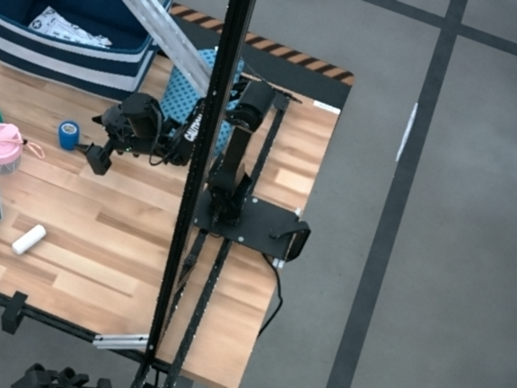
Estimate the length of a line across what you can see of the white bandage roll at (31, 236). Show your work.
True size ≈ 7.6 cm
Edges: (14, 250), (43, 228)
Size in the image = √((43 - 14)² + (250 - 228)²) = 36 px
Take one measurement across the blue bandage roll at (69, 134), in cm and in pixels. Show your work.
True size ≈ 6.6 cm
Edges: (69, 121), (69, 150)
Size in the image = 150 - 121 = 29 px
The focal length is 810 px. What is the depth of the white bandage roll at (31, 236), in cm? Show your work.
Distance = focal length · true size / size in the image = 810 · 7.6 / 36 = 171.0 cm
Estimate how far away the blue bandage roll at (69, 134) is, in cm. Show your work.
Distance = focal length · true size / size in the image = 810 · 6.6 / 29 = 184.3 cm
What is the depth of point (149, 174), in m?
1.823
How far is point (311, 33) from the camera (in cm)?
325.5
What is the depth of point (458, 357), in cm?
259.4
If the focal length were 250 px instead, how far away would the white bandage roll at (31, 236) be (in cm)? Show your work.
Distance = focal length · true size / size in the image = 250 · 7.6 / 36 = 52.8 cm
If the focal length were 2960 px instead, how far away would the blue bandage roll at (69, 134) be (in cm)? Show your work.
Distance = focal length · true size / size in the image = 2960 · 6.6 / 29 = 673.7 cm
